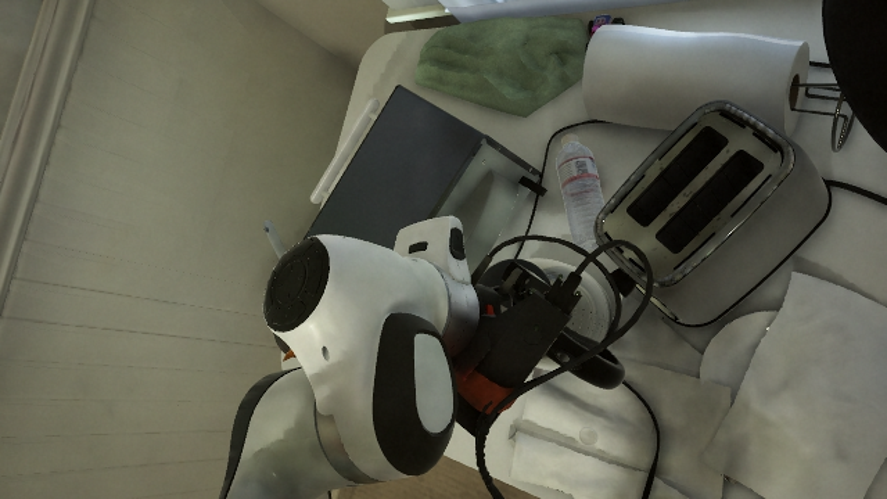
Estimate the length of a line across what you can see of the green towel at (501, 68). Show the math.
Actual size ≈ 17.8 cm
Opposite edges: (501, 16), (501, 112)
Apparent size = 112 − 16 = 96 px
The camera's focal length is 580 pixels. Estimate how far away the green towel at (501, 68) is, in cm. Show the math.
Depth = focal length × actual size ÷ apparent size = 580 × 17.8 ÷ 96 = 107.5 cm
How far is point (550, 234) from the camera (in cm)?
96.0
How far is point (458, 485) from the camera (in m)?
1.785
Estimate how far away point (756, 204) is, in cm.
62.2
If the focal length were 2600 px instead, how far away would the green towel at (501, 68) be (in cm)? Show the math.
Depth = focal length × actual size ÷ apparent size = 2600 × 17.8 ÷ 96 = 482.1 cm
